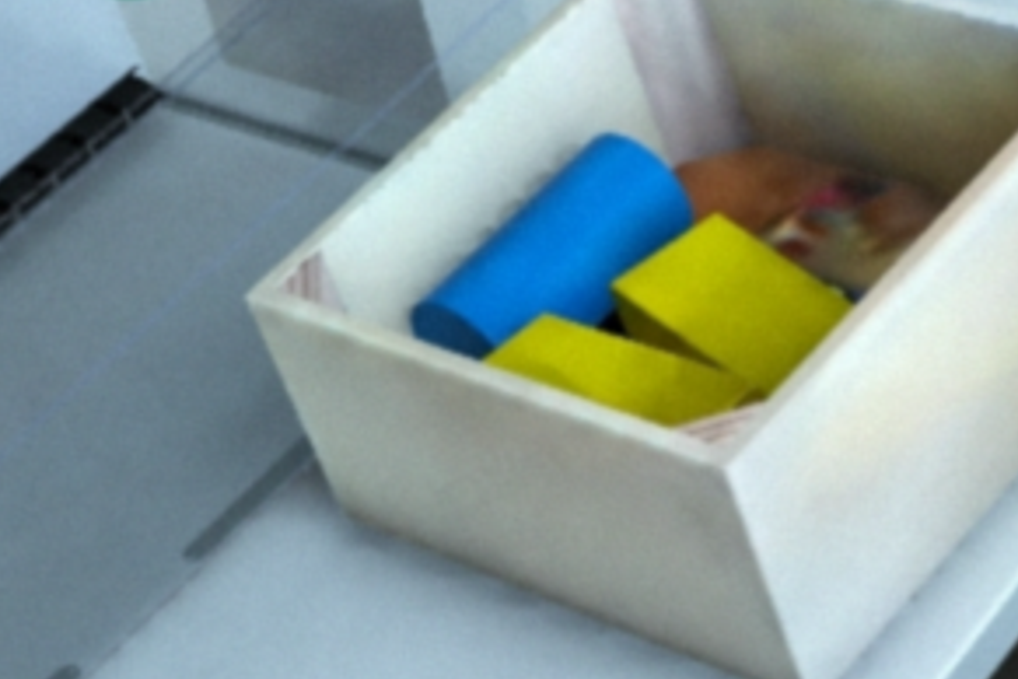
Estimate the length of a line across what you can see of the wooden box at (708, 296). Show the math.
Real size ≈ 15.3 cm
Endpoints: (472, 567), (968, 0)
Apparent size = √((968 - 472)² + (567 - 0)²) = 753 px
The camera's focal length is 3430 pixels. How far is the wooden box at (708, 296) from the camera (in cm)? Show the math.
Depth = focal length · real size / apparent size = 3430 · 15.3 / 753 = 69.7 cm
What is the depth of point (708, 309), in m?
0.71
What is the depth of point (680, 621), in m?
0.66
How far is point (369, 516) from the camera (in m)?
0.72
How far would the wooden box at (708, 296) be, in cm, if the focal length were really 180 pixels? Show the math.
Depth = focal length · real size / apparent size = 180 · 15.3 / 753 = 3.7 cm
